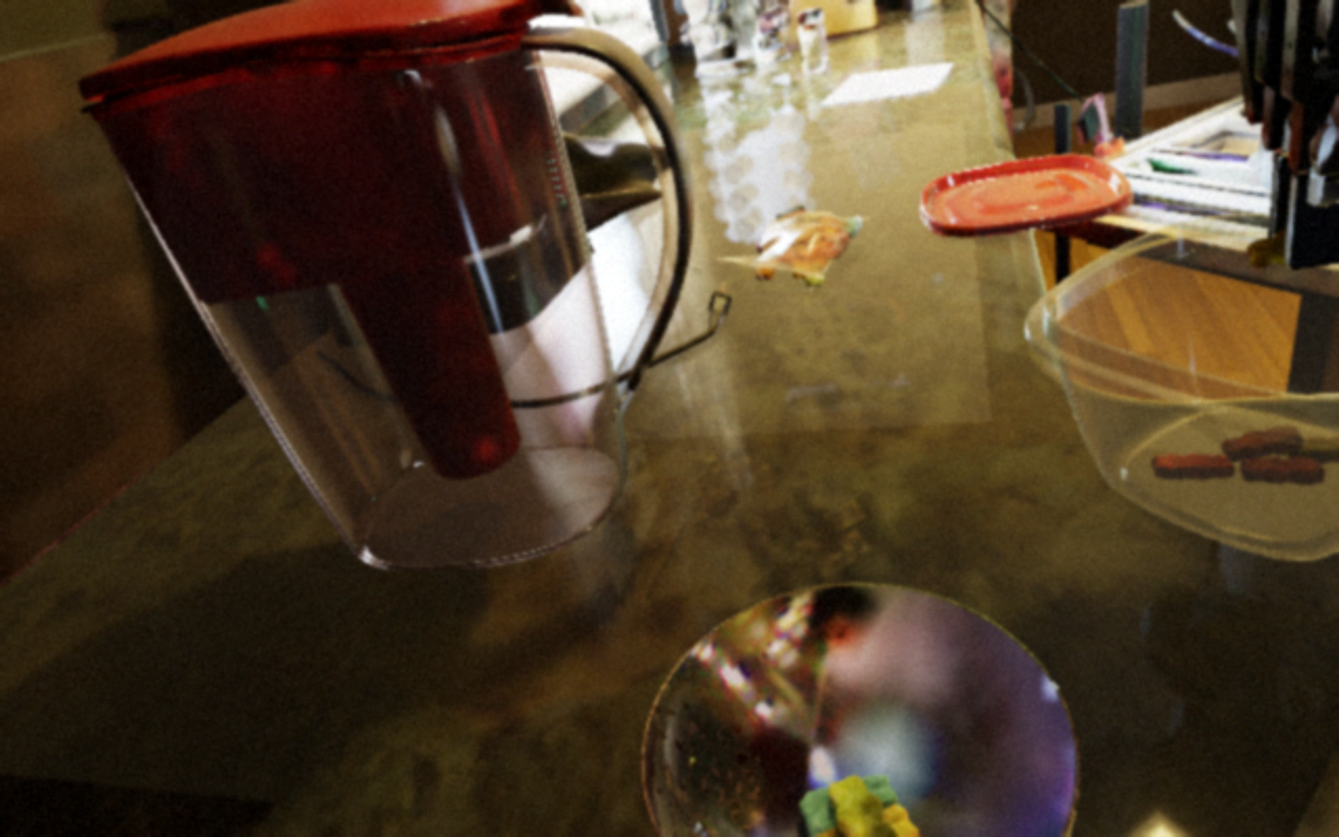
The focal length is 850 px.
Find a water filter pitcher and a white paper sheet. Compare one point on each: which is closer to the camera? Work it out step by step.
Water filter pitcher: pixel (419, 442), depth ≈ 39.5 cm
White paper sheet: pixel (894, 78), depth ≈ 122.6 cm
Depths: 39.5 < 122.6
Closer: water filter pitcher
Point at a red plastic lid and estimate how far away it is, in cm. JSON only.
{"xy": [1065, 197], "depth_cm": 68.5}
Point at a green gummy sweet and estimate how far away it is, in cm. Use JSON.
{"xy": [821, 808], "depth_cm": 27.6}
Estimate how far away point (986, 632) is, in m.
0.268
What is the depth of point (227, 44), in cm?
31.4
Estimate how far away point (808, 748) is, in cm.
29.7
